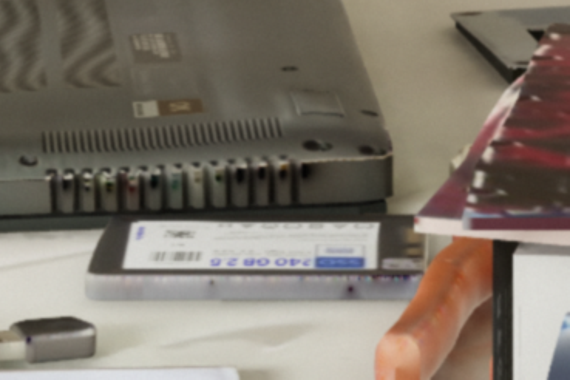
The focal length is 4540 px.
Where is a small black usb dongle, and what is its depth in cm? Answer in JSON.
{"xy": [59, 335], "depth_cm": 130.0}
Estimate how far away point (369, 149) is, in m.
1.44
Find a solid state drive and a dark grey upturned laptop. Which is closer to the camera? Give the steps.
Solid state drive: at (247, 254), depth ≈ 137.8 cm
Dark grey upturned laptop: at (65, 40), depth ≈ 159.2 cm
Depths: 137.8 < 159.2
Answer: solid state drive
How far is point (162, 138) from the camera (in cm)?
145.8
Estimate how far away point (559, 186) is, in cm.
108.0
